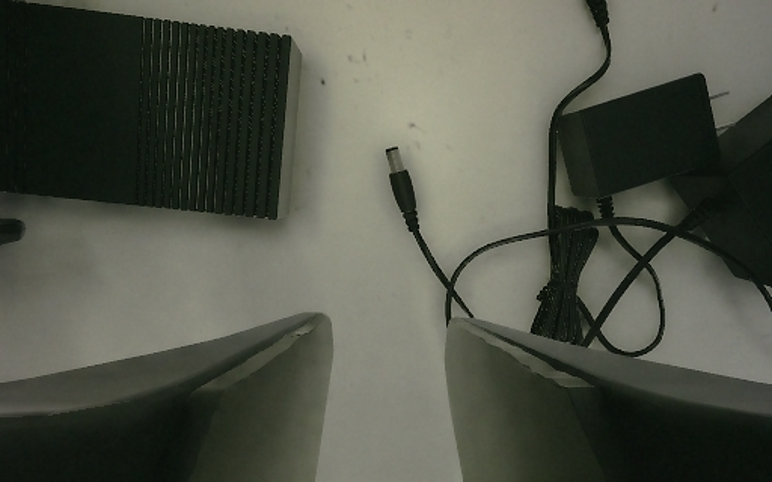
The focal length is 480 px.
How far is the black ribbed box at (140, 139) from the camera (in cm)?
16.8
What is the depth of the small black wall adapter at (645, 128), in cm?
18.3
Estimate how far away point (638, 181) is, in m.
0.182
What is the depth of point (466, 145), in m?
0.203
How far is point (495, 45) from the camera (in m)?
0.198
